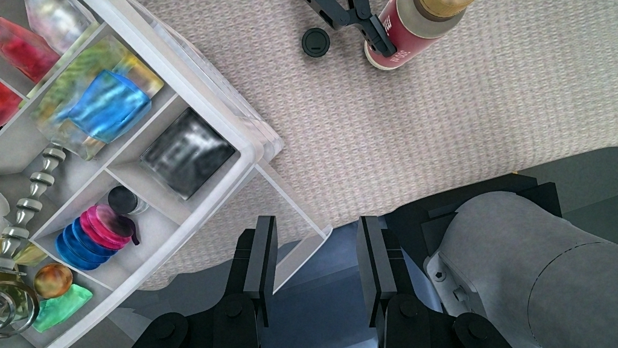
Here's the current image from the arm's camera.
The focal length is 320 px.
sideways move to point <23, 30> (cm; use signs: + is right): -13.6
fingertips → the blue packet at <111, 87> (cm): 13.5
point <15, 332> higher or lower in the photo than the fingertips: lower
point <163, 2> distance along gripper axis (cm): 31.7
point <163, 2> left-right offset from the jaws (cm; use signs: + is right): -16.8
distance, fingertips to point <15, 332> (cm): 19.9
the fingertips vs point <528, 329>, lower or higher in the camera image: higher
